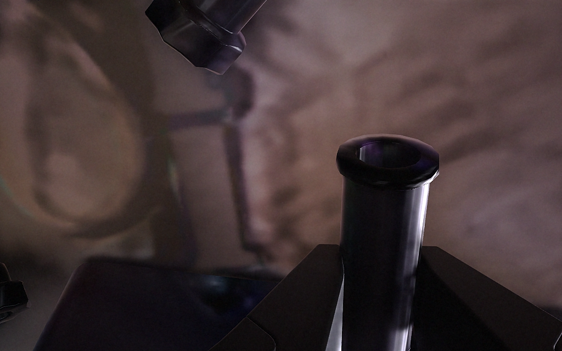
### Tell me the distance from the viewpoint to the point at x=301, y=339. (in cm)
Approximately 6.8cm

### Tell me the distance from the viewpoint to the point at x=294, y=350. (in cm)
Approximately 6.5cm

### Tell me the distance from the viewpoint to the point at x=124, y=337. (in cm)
Approximately 14.1cm

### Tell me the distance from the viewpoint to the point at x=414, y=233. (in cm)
Approximately 9.2cm

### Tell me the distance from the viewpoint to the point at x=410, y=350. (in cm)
Approximately 10.7cm

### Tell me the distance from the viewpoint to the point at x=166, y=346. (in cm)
Approximately 14.1cm

